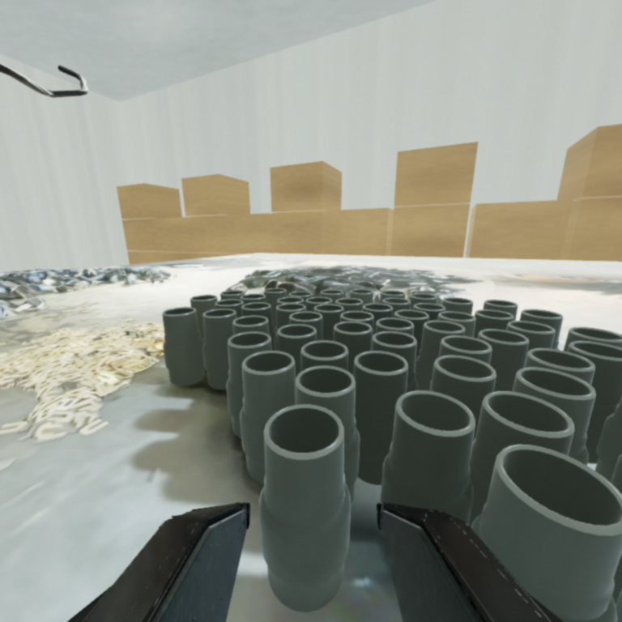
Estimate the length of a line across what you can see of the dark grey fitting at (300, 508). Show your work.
Real size: about 2.4 cm
Edge pixels: (259, 508), (350, 508)
Size in the image = 350 - 259 = 91 px
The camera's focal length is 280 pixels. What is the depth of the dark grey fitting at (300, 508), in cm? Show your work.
Distance = focal length * real size / size in the image = 280 * 2.4 / 91 = 7.4 cm
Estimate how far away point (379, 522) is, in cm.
7.1
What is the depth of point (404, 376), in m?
0.106
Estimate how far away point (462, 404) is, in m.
0.083
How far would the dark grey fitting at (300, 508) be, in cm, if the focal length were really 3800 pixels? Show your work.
Distance = focal length * real size / size in the image = 3800 * 2.4 / 91 = 100.2 cm
